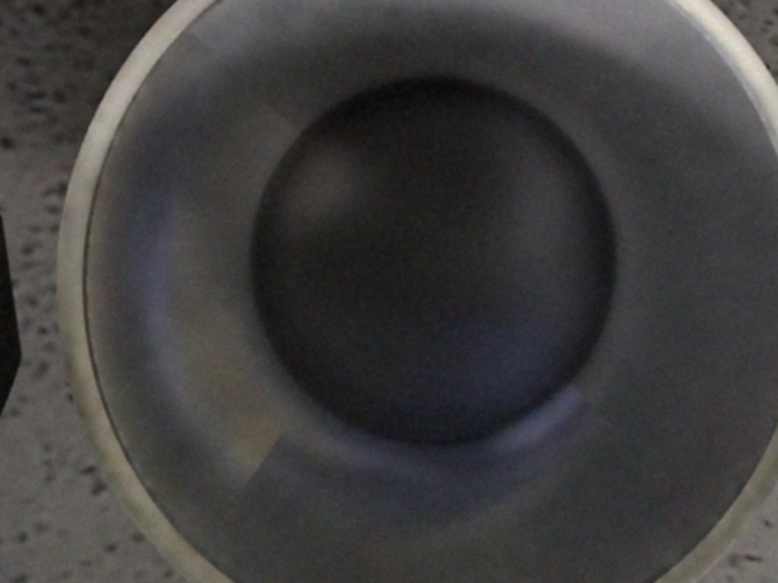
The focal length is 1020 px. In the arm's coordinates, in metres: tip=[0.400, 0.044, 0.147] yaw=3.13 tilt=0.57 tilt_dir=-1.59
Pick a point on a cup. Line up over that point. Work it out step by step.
Cup: at (564, 219)
Spot straight below the gripper: (428, 277)
Gap right in the picture ≈ 0.026 m
Gap up in the picture ≈ 0.012 m
Picture right, in the arm's axes = (cos(yaw), sin(yaw)) = (cos(3.13), sin(3.13)) = (-1.000, 0.012)
Picture up, in the arm's axes = (-sin(yaw), cos(yaw)) = (-0.012, -1.000)
Move = gap right × picture right + gap up × picture up = 0.026 × (-1.000, 0.012) + 0.012 × (-0.012, -1.000) = (-0.026, -0.012) m
Goal = tip + move = (0.400, 0.044) + (-0.026, -0.012) = (0.374, 0.032) m
Distance to move = √((-0.026)² + (-0.012)²) = 0.029 m
Lined up already (within 0.02 m)? 0.029 ≥ 0.02, so no
